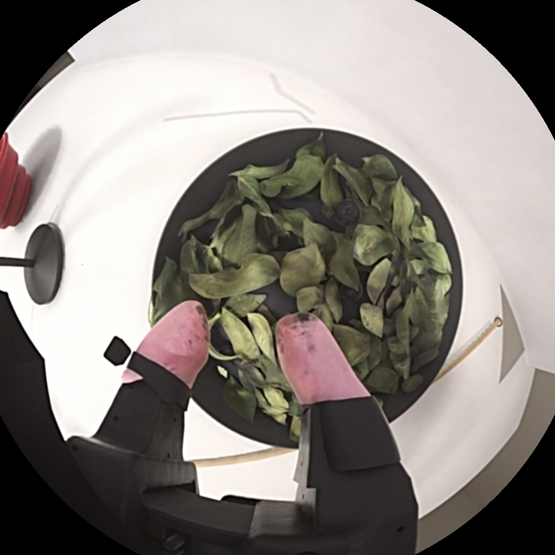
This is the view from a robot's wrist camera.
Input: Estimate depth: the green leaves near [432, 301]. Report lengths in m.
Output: 0.145 metres, roughly.
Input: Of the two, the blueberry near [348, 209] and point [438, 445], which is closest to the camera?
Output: The blueberry near [348, 209] is the nearer one.
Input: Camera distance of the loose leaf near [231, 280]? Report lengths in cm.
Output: It's roughly 12.6 centimetres from the lens.
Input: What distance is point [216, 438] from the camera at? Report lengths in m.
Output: I'd estimate 0.142 metres.
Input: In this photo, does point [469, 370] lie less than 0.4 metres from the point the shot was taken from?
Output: Yes
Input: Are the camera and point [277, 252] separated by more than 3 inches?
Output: Yes
